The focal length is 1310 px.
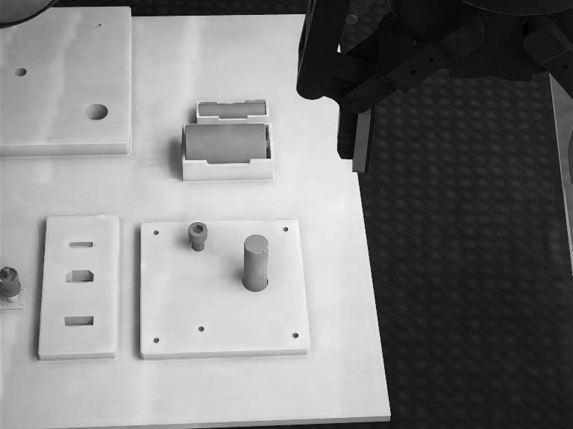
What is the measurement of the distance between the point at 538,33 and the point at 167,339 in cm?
43.9

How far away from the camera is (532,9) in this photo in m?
0.439

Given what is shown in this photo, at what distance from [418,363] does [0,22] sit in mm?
368

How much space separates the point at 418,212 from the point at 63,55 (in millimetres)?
300

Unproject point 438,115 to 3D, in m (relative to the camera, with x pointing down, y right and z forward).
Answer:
(-0.077, 0.117, 1.013)

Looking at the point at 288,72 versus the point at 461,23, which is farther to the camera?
the point at 288,72

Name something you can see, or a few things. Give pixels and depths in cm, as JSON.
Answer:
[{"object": "thick gray cylinder", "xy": [242, 150], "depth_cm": 93.6}, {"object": "gray cylinder peg", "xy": [257, 283], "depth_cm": 87.1}, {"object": "small gray bolt", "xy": [194, 234], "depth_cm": 88.2}, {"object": "gray stepped cylinder", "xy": [12, 277], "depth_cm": 85.6}, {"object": "thin gray rod", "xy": [212, 109], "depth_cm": 97.7}]

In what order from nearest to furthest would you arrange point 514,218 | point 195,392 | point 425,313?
1. point 195,392
2. point 425,313
3. point 514,218

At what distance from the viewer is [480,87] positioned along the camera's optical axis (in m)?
1.035

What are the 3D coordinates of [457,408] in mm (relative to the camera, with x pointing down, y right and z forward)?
(125, 110, 842)

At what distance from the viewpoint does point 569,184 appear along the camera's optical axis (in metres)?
2.040

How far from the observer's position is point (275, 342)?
0.851 m

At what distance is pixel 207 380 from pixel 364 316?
0.117m

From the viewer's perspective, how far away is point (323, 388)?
0.840 meters

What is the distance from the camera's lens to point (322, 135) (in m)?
0.985

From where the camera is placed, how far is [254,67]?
3.378ft

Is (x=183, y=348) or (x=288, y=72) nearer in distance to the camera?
(x=183, y=348)

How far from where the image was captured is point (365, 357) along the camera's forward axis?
857mm
